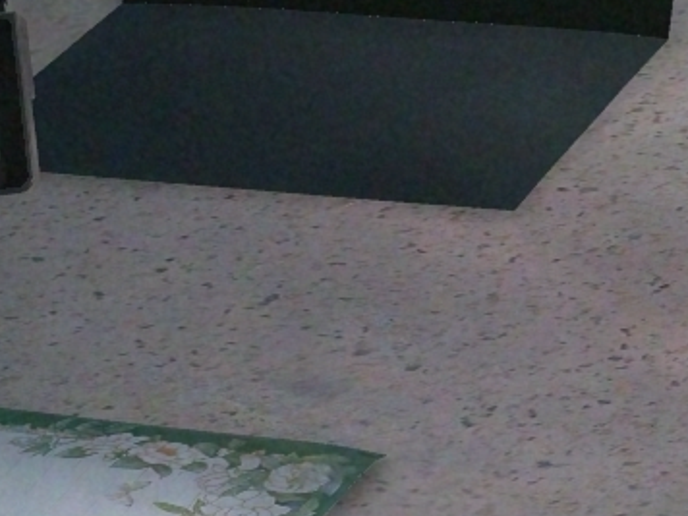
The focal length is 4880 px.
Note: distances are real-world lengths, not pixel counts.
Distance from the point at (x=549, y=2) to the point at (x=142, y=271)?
0.19 meters
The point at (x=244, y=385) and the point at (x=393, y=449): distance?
0.06 meters
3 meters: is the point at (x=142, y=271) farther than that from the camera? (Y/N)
N
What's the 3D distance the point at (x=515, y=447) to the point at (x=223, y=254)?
0.15 meters
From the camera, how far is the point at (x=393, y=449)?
1.19 meters
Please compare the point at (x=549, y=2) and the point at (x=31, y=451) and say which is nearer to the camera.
the point at (x=31, y=451)
